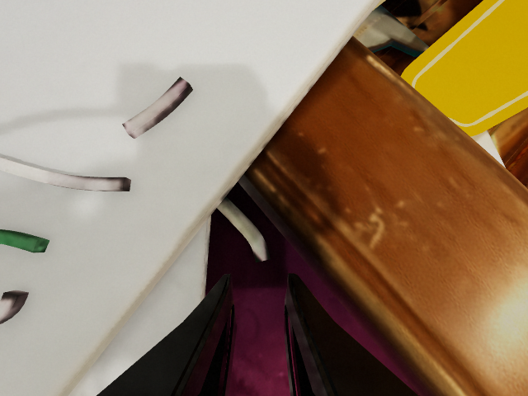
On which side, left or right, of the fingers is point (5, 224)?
left
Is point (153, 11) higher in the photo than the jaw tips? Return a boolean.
true
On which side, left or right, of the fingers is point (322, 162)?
right
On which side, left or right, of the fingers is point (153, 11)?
left
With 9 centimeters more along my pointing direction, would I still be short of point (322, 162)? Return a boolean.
false
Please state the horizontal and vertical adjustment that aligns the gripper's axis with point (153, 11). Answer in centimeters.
left 6.0 centimeters, then up 12.2 centimeters
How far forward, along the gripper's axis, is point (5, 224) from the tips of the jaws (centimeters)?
2.1 centimeters
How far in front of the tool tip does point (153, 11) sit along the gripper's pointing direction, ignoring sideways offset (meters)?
0.086 meters
